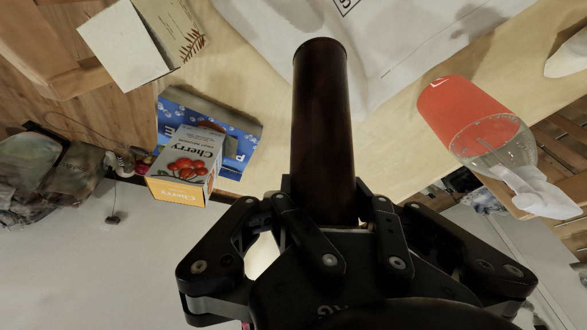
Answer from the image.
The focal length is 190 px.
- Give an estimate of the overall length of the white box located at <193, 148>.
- 15.2 cm
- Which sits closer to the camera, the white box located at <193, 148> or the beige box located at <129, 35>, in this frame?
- the beige box
